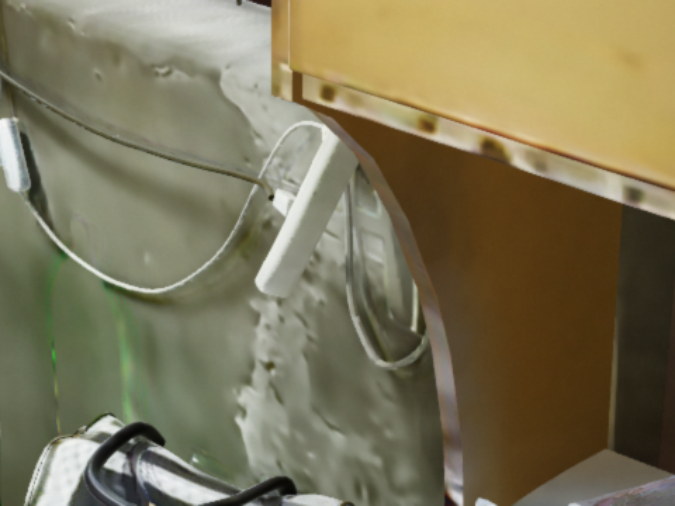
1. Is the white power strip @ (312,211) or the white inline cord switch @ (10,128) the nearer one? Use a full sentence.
Measured from the camera, the closer of the white power strip @ (312,211) and the white inline cord switch @ (10,128) is the white power strip.
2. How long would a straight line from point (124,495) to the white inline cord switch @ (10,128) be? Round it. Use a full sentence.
The white inline cord switch @ (10,128) lies at a distance from point (124,495) of about 0.3 m.
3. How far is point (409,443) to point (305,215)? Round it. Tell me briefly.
distance from point (409,443) to point (305,215) is roughly 0.2 m
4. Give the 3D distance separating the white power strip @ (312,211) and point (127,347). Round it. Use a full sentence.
The Euclidean distance from the white power strip @ (312,211) to point (127,347) measures 0.3 m.
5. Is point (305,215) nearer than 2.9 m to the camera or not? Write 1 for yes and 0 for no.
1
